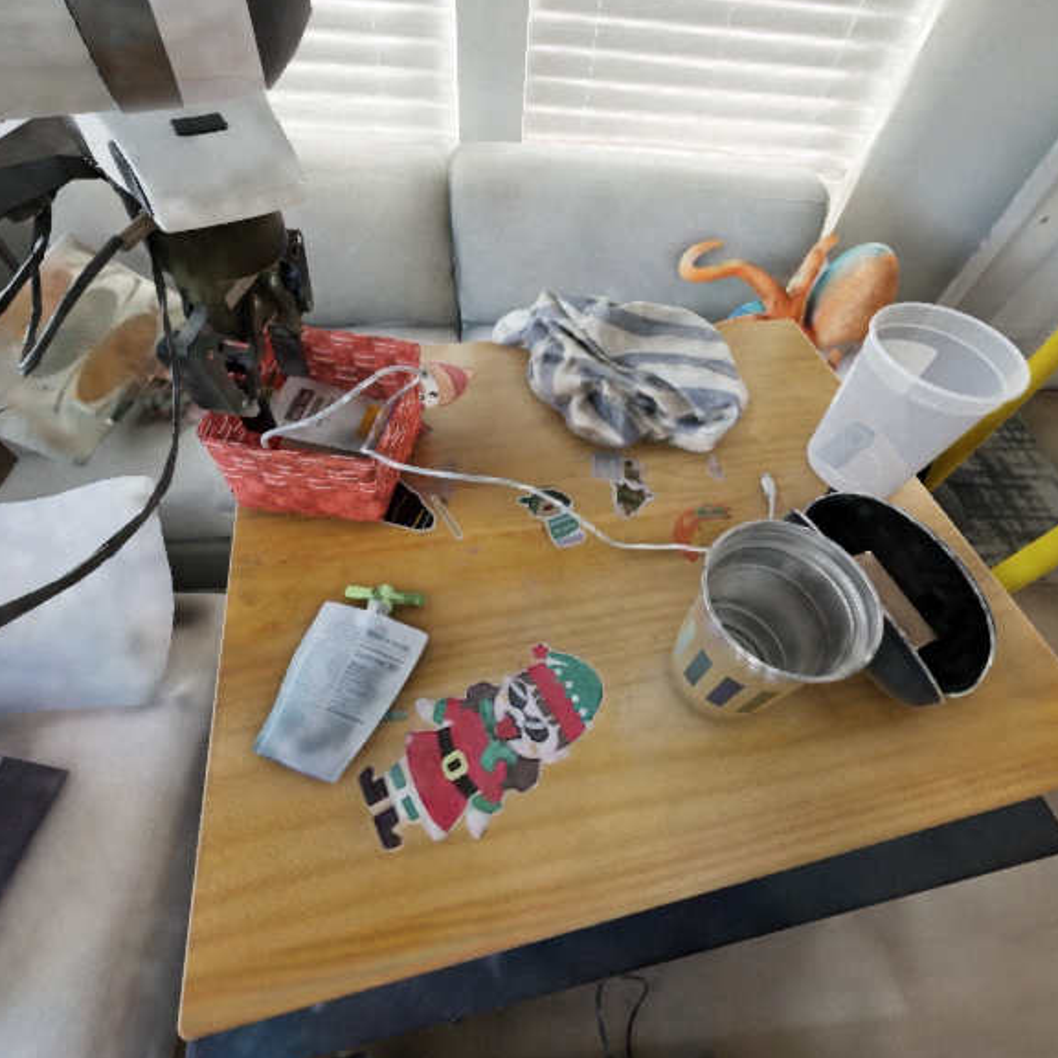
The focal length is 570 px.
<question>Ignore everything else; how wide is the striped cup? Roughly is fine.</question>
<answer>Roughly 0.12m</answer>
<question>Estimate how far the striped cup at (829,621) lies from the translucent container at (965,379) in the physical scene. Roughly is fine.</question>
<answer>Roughly 0.29m</answer>
